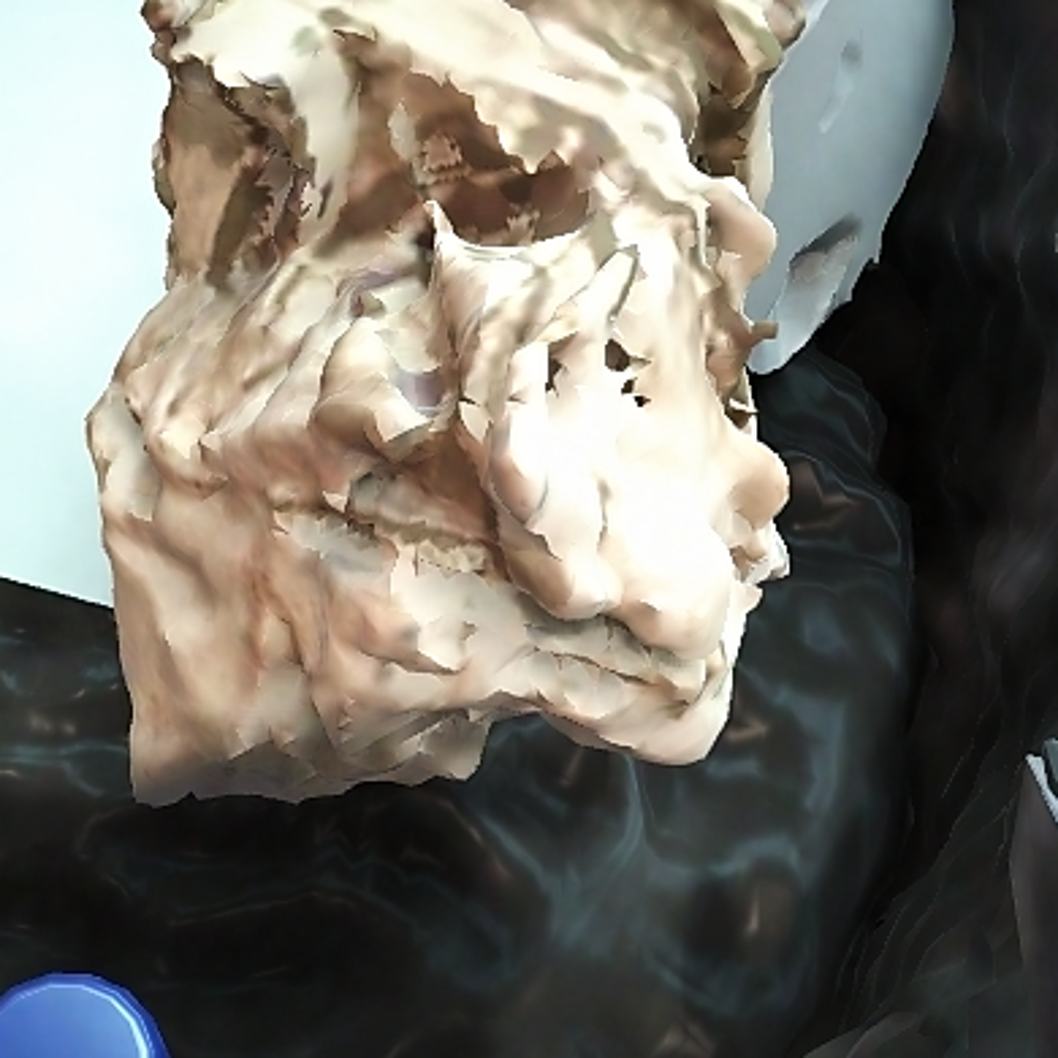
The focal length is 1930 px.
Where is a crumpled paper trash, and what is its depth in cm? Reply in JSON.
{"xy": [326, 600], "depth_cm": 14.1}
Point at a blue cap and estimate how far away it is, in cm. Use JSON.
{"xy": [61, 1051], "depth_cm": 16.6}
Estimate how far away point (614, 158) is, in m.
0.144
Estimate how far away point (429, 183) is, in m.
0.153
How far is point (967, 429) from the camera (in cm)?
21.9
